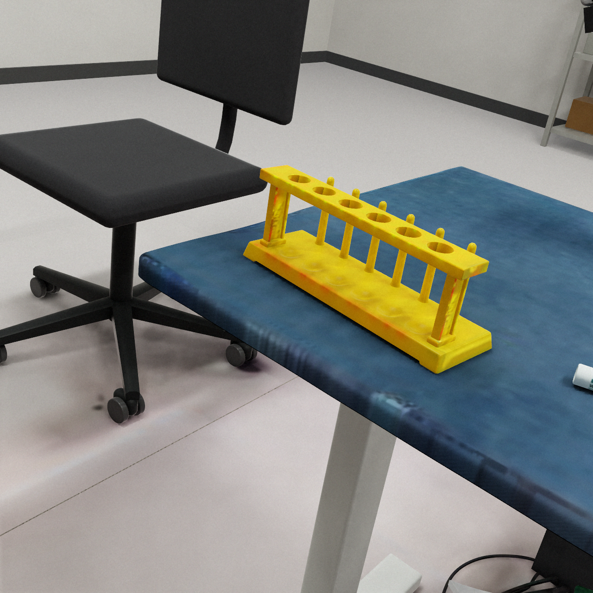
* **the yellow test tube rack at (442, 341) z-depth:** 0.60 m
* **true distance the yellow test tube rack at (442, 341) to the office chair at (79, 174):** 1.10 m
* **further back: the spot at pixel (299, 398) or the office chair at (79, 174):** The spot at pixel (299, 398)
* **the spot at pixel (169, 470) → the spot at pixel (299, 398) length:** 0.40 m
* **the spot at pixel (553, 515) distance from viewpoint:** 0.48 m
